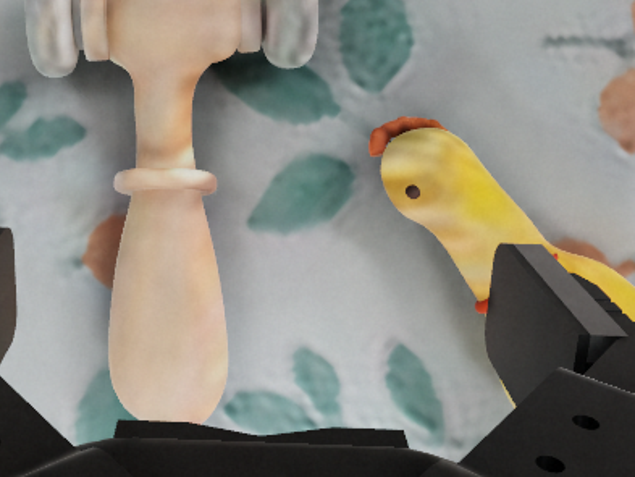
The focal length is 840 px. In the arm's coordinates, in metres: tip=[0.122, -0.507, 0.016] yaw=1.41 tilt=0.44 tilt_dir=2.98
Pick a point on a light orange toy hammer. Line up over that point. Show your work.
Light orange toy hammer: pixel (154, 327)
Spot straight below the gripper: (244, 281)
Gap right in the image ≈ -0.022 m
Gap up in the image ≈ -0.013 m
Image right, in the arm's axes = (cos(yaw), sin(yaw)) = (cos(1.41), sin(1.41)) = (0.160, 0.987)
Image up, in the arm's axes = (-sin(yaw), cos(yaw)) = (-0.987, 0.160)
Move = gap right * image right + gap up * image up = -0.022 * (0.160, 0.987) + (-0.013) * (-0.987, 0.160) = (0.009, -0.024) m
New position = tip + move = (0.122, -0.507) + (0.009, -0.024) = (0.131, -0.531) m
Distance to move = sqrt(0.009^2 + (-0.024)^2) = 0.026 m
Lined up before moving (within 0.02 m)? 0.026 >= 0.02, so no
